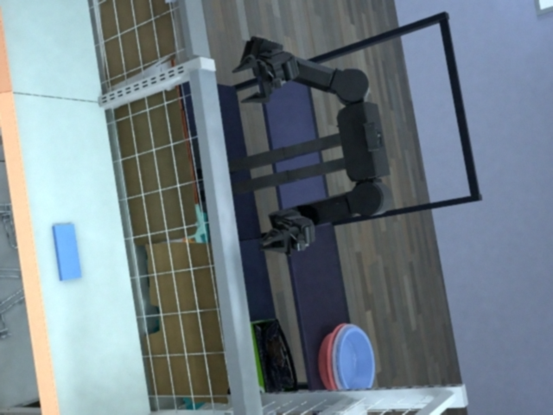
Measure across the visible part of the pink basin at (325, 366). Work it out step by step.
True size ≈ 28.2 cm
Edge pixels: (325, 388), (333, 330)
Apparent size = √((333 - 325)² + (388 - 330)²) = 59 px
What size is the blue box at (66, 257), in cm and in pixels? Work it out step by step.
True size ≈ 14.0 cm
Edge pixels: (62, 224), (70, 279)
Apparent size = √((70 - 62)² + (279 - 224)²) = 56 px
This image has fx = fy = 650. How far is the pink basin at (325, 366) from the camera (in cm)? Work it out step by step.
Distance from the camera = focal length · true size / apparent size = 650 · 28.2 / 59 = 310.7 cm
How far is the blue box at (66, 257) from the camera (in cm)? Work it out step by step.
Distance from the camera = focal length · true size / apparent size = 650 · 14.0 / 56 = 162.5 cm
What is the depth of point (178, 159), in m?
1.753
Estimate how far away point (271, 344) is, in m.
3.346
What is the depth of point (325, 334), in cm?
327.2
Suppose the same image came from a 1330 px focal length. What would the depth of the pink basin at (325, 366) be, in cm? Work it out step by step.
Distance from the camera = focal length · true size / apparent size = 1330 · 28.2 / 59 = 635.7 cm
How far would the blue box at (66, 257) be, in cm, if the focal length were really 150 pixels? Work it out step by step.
Distance from the camera = focal length · true size / apparent size = 150 · 14.0 / 56 = 37.5 cm
